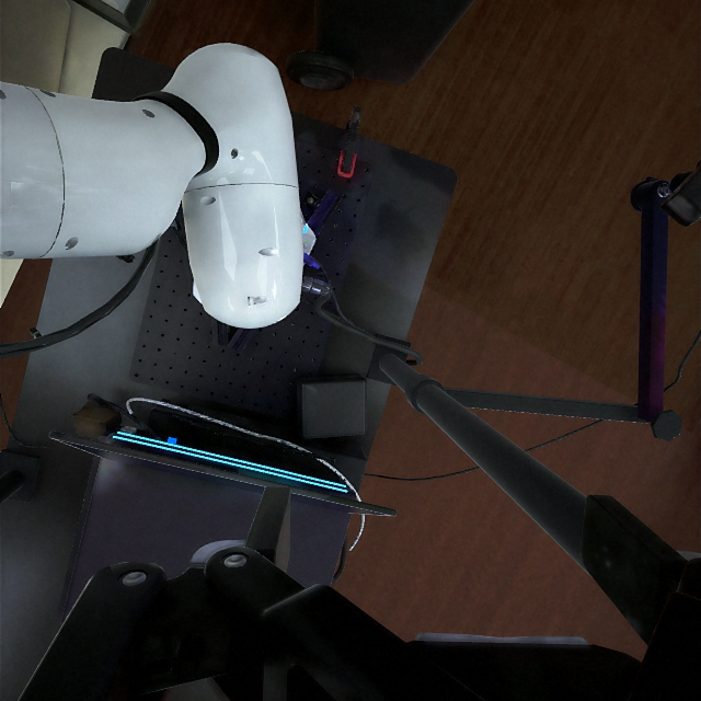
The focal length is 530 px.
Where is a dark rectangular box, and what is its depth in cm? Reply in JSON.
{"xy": [324, 413], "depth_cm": 88.2}
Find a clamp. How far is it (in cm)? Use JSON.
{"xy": [344, 169], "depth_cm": 85.9}
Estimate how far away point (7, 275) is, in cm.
159.4
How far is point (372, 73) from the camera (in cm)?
158.6
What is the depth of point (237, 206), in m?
0.46
